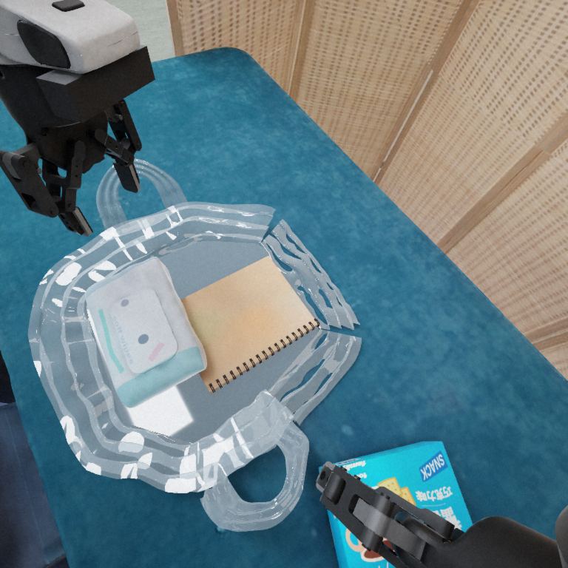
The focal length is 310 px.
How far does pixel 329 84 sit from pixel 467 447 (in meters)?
1.132

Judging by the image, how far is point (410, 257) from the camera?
0.590 meters

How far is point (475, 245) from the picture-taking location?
1.189 meters

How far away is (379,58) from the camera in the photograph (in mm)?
1036

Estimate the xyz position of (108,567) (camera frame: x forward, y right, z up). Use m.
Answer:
(0.343, -0.194, -0.313)

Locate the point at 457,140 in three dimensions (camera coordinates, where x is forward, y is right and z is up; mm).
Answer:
(1129, 629, 522)

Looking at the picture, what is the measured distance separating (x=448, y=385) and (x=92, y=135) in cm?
56.8

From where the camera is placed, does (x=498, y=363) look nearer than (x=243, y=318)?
No

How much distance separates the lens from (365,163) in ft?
4.802

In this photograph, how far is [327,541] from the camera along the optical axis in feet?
1.241

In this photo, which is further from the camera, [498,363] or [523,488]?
[498,363]

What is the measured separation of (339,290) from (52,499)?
18.58 inches

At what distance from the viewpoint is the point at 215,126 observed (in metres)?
0.684

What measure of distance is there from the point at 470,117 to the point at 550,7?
307 millimetres

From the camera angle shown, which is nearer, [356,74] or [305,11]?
[305,11]

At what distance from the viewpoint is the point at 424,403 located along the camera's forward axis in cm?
46.9

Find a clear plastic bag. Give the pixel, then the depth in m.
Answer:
(177, 423), 0.413 m

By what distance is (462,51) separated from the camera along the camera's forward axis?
3.300 feet

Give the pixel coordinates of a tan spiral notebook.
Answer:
(250, 327)
